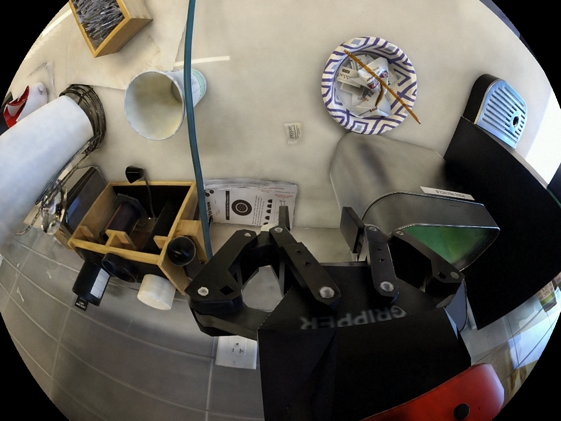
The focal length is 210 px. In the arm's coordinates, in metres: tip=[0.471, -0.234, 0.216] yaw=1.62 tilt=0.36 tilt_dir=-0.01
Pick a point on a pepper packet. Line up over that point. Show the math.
Pepper packet: at (295, 135)
Where the gripper would land: (299, 126)
Gap right in the image ≈ -0.007 m
Gap up in the image ≈ -0.016 m
Image right, in the arm's axes = (cos(yaw), sin(yaw)) = (cos(1.62), sin(1.62)) = (-0.049, 0.999)
Image up, in the arm's axes = (-sin(yaw), cos(yaw)) = (-0.999, -0.049)
Move = gap right · image right + gap up · image up = -0.007 · (-0.049, 0.999) + (-0.016) · (-0.999, -0.049) = (0.016, -0.006) m
Target = tip + move = (0.471, -0.234) + (0.016, -0.006) = (0.487, -0.240) m
Distance to move = √(0.016² + (-0.006)²) = 0.017 m
Lined up to begin with (within 0.02 m)? 0.017 < 0.02, so yes
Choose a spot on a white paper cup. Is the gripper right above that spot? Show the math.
White paper cup: at (152, 91)
Where the gripper would land: (299, 126)
Gap right in the image ≈ -0.211 m
Gap up in the image ≈ 0.087 m
Image right, in the arm's axes = (cos(yaw), sin(yaw)) = (cos(1.62), sin(1.62)) = (-0.049, 0.999)
Image up, in the arm's axes = (-sin(yaw), cos(yaw)) = (-0.999, -0.049)
Move = gap right · image right + gap up · image up = -0.211 · (-0.049, 0.999) + 0.087 · (-0.999, -0.049) = (-0.077, -0.215) m
Target = tip + move = (0.471, -0.234) + (-0.077, -0.215) = (0.394, -0.449) m
Distance to move = √((-0.077)² + (-0.215)²) = 0.228 m
Lined up (within 0.02 m)? 0.228 ≥ 0.02, so no
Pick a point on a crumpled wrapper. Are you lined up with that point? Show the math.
Crumpled wrapper: at (371, 103)
Where the gripper would land: (299, 126)
Gap right in the image ≈ 0.105 m
Gap up in the image ≈ 0.058 m
Image right, in the arm's axes = (cos(yaw), sin(yaw)) = (cos(1.62), sin(1.62)) = (-0.049, 0.999)
Image up, in the arm's axes = (-sin(yaw), cos(yaw)) = (-0.999, -0.049)
Move = gap right · image right + gap up · image up = 0.105 · (-0.049, 0.999) + 0.058 · (-0.999, -0.049) = (-0.063, 0.102) m
Target = tip + move = (0.471, -0.234) + (-0.063, 0.102) = (0.408, -0.132) m
Distance to move = √((-0.063)² + 0.102²) = 0.120 m
Lined up (within 0.02 m)? 0.120 ≥ 0.02, so no
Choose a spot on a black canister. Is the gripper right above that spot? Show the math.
Black canister: at (85, 289)
Where the gripper would land: (299, 126)
Gap right in the image ≈ -0.380 m
Gap up in the image ≈ -0.151 m
Image right, in the arm's axes = (cos(yaw), sin(yaw)) = (cos(1.62), sin(1.62)) = (-0.049, 0.999)
Image up, in the arm's axes = (-sin(yaw), cos(yaw)) = (-0.999, -0.049)
Move = gap right · image right + gap up · image up = -0.380 · (-0.049, 0.999) + (-0.151) · (-0.999, -0.049) = (0.169, -0.372) m
Target = tip + move = (0.471, -0.234) + (0.169, -0.372) = (0.640, -0.606) m
Distance to move = √(0.169² + (-0.372)²) = 0.409 m
Lined up (within 0.02 m)? 0.409 ≥ 0.02, so no
